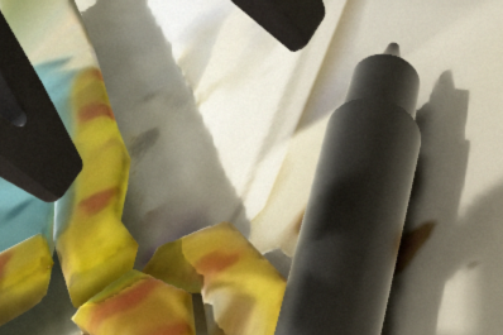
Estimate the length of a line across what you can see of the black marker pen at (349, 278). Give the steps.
Physical size ~ 1.9 cm
Opposite edges: (290, 266), (390, 287)
Size in pixels = sqrt((390 - 290)**2 + (287 - 266)**2) = 102 px
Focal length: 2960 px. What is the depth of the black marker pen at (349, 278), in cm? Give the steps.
Depth = focal length * physical size / size in pixels = 2960 * 1.9 / 102 = 55.1 cm
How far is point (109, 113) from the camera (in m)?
0.660
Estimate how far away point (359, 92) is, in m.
0.589
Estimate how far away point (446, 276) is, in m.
0.548
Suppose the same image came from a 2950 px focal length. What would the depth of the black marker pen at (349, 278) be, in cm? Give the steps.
Depth = focal length * physical size / size in pixels = 2950 * 1.9 / 102 = 55.0 cm
